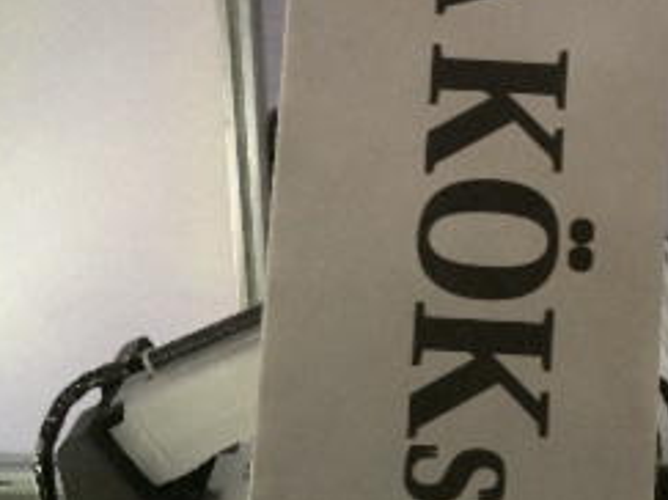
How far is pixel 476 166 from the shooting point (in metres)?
0.070

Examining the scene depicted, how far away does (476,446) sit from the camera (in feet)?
0.229

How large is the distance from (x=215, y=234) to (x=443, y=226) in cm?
72.4

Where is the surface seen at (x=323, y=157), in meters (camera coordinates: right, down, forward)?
(-0.001, -0.008, 0.073)

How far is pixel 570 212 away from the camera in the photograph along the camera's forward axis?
69mm

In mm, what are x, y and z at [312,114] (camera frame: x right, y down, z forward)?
(-2, -12, 73)

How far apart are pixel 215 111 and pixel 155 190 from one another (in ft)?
0.322

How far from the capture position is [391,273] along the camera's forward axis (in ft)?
0.234

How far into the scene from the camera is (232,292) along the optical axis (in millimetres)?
814

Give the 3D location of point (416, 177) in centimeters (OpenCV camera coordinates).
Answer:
(0.7, -0.6, 7.1)

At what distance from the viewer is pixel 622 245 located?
6.8cm

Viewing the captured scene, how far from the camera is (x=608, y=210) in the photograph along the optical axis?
6.8 cm

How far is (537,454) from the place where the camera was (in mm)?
69

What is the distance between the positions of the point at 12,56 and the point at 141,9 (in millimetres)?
119

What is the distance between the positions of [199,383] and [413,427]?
1.275ft

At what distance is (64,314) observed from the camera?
843 mm
